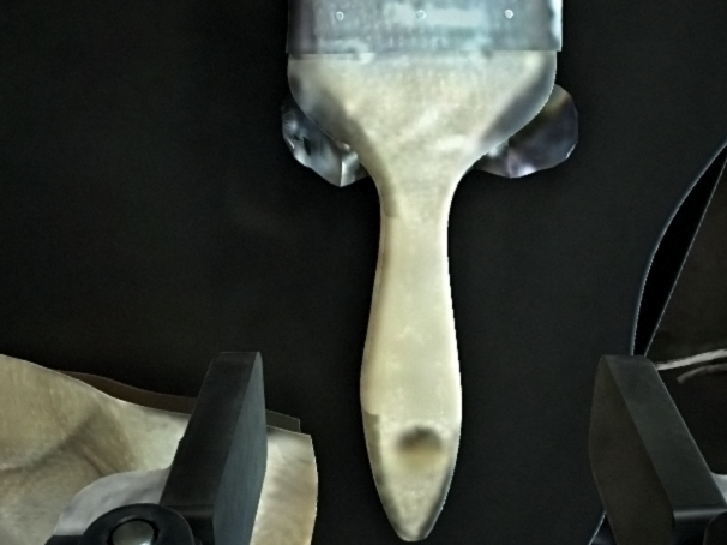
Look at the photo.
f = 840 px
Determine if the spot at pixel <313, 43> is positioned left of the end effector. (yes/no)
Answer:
yes
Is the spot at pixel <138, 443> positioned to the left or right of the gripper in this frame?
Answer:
Confirmed: left.
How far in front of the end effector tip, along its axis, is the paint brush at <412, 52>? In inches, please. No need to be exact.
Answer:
That'd be 2 inches.
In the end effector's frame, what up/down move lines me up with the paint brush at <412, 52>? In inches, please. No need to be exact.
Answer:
Move 2 inches up.
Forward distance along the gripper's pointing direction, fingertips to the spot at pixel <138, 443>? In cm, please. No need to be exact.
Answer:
4 centimeters in the pointing direction.
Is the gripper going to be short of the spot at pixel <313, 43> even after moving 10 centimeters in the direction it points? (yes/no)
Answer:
no
